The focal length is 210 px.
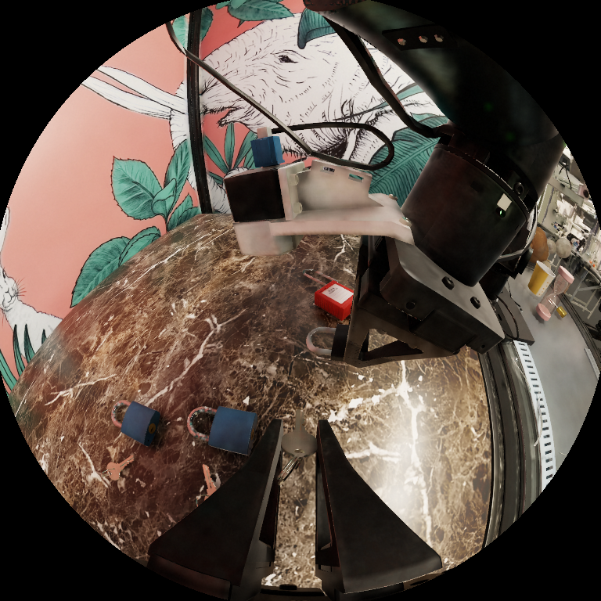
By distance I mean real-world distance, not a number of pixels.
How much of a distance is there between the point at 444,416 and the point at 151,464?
0.908ft

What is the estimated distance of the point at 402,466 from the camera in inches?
4.87

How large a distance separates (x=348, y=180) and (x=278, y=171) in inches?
1.24

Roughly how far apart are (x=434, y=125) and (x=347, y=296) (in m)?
0.518

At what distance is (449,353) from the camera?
0.297ft

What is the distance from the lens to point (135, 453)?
0.389 ft

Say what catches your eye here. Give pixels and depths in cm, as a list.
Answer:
- pink hourglass (541, 308): 23.2 cm
- key (297, 441): 8.1 cm
- blue padlock (235, 425): 14.4 cm
- red padlock (339, 302): 24.5 cm
- black padlock (339, 333): 16.5 cm
- yellow paper cup (540, 279): 26.4 cm

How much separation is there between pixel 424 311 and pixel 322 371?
0.153 metres

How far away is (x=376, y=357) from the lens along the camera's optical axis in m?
0.132

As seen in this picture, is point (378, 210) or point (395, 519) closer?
point (395, 519)

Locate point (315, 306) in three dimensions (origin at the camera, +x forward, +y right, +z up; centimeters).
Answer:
(27.2, 2.0, -0.8)

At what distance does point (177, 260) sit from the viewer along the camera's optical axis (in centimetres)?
37.4

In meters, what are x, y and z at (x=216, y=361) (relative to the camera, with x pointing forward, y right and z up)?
(0.208, -0.090, -0.065)

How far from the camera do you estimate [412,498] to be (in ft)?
0.327

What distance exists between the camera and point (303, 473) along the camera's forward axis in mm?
128

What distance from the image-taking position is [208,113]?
17.56 inches

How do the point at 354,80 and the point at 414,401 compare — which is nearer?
the point at 414,401

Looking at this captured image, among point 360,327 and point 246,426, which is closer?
point 360,327
